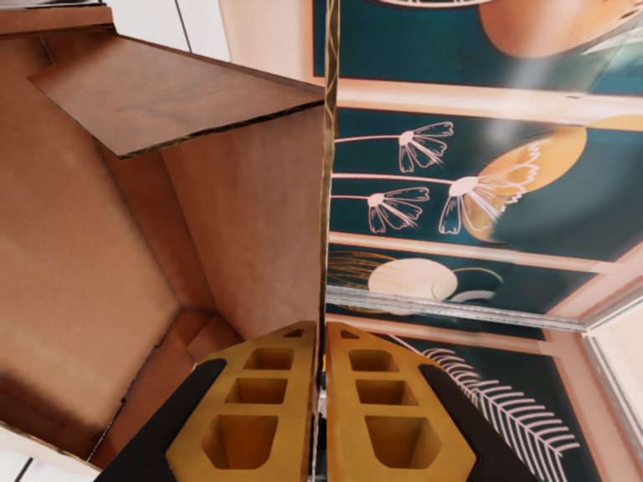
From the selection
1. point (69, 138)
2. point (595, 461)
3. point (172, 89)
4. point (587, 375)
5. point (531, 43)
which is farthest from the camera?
point (587, 375)

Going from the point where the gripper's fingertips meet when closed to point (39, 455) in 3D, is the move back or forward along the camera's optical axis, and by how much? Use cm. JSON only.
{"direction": "forward", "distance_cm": 7.3}

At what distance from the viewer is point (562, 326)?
818 millimetres

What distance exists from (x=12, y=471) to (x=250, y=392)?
0.783 feet

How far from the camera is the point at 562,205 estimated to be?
55.2 cm

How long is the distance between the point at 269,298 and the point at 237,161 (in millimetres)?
95

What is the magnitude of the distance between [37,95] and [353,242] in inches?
24.26

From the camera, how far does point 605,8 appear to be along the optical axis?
337 millimetres

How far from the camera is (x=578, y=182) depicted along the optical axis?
511 mm

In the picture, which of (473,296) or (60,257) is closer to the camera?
(60,257)

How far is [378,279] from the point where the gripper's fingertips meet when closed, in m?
0.759

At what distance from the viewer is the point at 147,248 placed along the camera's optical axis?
267mm

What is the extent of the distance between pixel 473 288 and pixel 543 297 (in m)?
0.193

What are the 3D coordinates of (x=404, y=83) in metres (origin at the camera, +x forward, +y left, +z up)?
(0.427, -0.128, 0.242)

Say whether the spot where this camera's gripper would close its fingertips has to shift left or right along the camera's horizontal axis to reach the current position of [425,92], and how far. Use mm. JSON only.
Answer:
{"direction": "right", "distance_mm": 162}

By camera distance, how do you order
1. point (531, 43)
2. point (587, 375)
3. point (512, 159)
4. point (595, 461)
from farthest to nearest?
point (587, 375) > point (595, 461) > point (512, 159) > point (531, 43)

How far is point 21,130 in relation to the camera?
157 millimetres

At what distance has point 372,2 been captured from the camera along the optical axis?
362mm

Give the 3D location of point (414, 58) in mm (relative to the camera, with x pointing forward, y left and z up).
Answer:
(402, -134, 263)

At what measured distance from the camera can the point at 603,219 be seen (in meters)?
0.564

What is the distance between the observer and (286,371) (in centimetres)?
6.0

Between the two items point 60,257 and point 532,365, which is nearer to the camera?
point 60,257

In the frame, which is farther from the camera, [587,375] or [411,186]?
[587,375]

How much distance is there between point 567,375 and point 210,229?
3.305 ft

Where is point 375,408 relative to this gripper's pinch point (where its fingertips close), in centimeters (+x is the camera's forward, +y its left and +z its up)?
(-4.6, -1.0, 0.1)

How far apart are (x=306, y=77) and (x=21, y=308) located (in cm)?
43.4

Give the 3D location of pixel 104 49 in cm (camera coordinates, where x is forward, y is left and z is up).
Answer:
(13.6, 10.6, 9.3)
